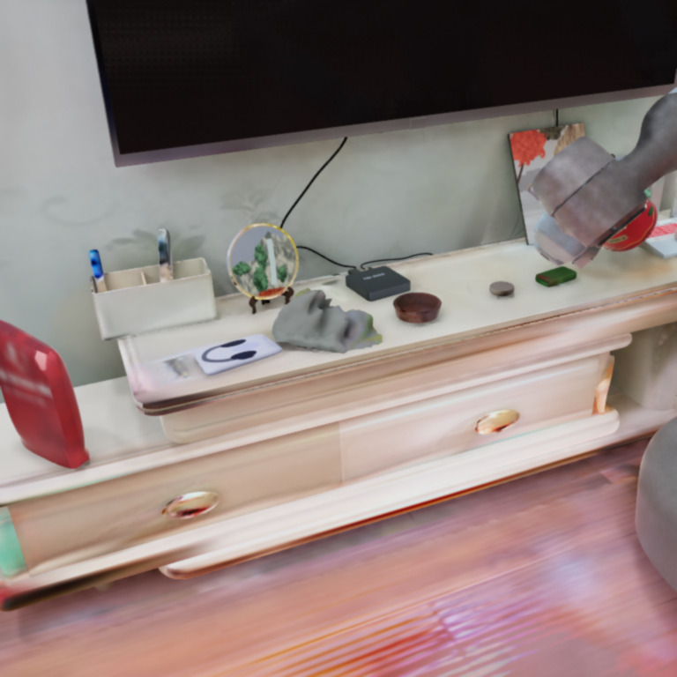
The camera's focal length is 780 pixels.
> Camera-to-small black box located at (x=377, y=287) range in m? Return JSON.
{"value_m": 1.53}
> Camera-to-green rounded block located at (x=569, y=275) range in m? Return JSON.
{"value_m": 1.55}
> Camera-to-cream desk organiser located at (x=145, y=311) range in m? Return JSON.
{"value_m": 1.43}
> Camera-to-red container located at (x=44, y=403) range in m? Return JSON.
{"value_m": 1.24}
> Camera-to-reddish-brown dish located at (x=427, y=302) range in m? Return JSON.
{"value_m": 1.48}
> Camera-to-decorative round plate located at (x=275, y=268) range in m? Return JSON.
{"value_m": 1.50}
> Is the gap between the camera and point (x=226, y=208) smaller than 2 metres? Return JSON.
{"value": true}
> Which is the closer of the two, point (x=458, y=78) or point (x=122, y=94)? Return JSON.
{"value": "point (x=122, y=94)"}
